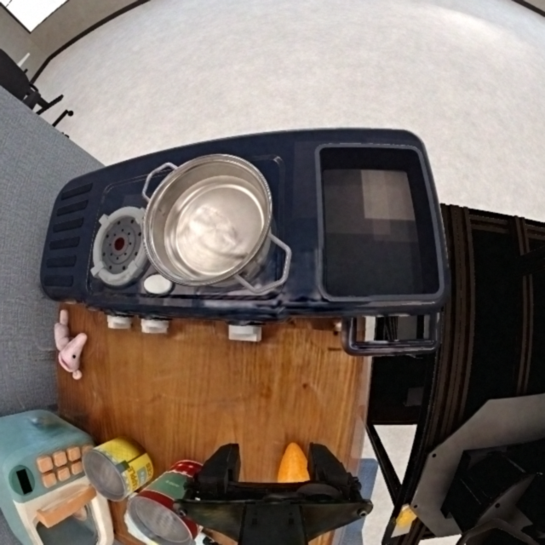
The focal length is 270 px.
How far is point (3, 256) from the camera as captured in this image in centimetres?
21.9

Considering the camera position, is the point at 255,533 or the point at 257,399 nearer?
the point at 255,533

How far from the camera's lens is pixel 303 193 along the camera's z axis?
209mm

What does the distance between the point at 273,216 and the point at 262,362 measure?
0.422 ft

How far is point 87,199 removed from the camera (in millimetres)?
262

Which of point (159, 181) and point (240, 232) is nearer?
point (240, 232)

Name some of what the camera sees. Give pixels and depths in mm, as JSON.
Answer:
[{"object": "white stove button", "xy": [155, 284], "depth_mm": 218}, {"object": "silver pot", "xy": [199, 205], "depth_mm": 214}, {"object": "stove knob", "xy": [233, 334], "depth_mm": 220}, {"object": "pink plush toy", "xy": [72, 348], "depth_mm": 257}]

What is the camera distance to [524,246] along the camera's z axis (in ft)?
0.762

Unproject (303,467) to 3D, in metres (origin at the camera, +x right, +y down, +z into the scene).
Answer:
(0.027, 0.167, 0.186)

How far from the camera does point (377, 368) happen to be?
715 millimetres

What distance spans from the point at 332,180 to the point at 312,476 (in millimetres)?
244

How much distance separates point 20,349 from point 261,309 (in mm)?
349

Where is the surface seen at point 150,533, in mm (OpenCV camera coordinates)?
(-113, 241, 141)

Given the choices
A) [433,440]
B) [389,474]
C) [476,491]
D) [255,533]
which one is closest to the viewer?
[255,533]

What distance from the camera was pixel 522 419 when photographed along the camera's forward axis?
0.176 meters

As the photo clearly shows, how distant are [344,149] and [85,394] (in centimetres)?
41.2

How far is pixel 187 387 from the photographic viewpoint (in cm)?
24.0

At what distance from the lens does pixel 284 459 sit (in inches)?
7.58
